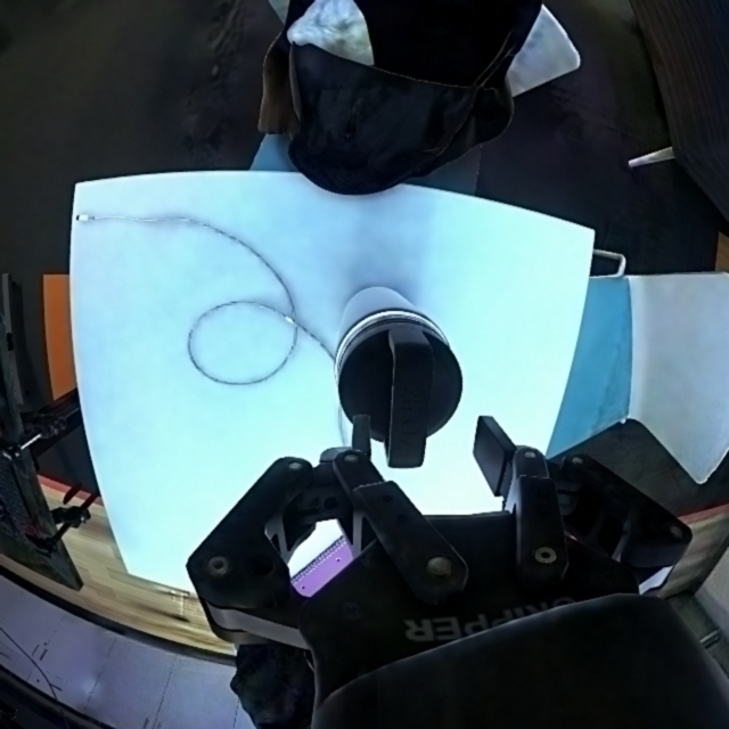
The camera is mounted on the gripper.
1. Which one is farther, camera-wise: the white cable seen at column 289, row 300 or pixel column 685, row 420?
Pixel column 685, row 420.
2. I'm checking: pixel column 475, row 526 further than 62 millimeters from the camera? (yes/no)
Yes.
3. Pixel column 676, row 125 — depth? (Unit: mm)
~704 millimeters.
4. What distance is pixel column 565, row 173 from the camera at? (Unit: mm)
~1049 millimeters.
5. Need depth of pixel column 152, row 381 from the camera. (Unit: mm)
~458 millimeters.
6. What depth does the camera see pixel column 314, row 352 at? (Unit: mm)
~454 millimeters.
